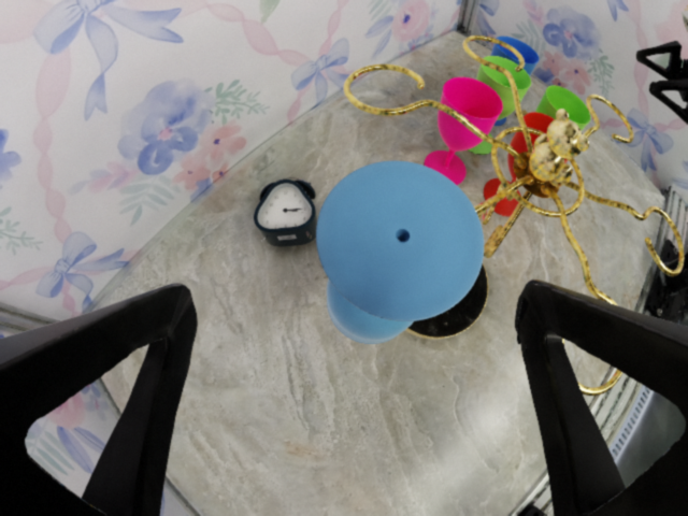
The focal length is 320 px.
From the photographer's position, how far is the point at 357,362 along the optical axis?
40.9cm

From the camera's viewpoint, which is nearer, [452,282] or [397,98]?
[452,282]

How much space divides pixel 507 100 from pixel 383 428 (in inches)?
19.42

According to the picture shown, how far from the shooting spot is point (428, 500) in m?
0.34

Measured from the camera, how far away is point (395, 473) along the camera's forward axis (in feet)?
1.16

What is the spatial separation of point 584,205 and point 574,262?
0.13m

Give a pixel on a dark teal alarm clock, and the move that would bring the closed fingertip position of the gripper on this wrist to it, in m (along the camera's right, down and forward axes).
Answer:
[291,205], offset (-0.077, -0.086, 0.359)

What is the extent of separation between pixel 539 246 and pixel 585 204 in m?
0.17

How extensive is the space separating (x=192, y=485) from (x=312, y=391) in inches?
9.51

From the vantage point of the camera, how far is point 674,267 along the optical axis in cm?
37.6

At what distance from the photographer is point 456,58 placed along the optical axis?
2.034 feet

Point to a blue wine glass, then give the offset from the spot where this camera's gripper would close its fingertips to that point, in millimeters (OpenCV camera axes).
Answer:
[372, 239], offset (8, -21, 58)

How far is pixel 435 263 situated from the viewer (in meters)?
0.13

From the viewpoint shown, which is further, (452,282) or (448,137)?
(448,137)

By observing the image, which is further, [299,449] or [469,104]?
[469,104]

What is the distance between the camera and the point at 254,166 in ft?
1.71

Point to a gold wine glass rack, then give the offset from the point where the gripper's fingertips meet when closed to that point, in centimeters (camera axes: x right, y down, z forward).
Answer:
[565,138], offset (10.9, -7.4, 4.8)

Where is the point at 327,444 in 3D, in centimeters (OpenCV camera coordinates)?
(-2.2, 24.7, 37.2)

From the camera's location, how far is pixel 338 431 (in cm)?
37.8

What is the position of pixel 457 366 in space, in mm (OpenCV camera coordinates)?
(156, 149, 402)
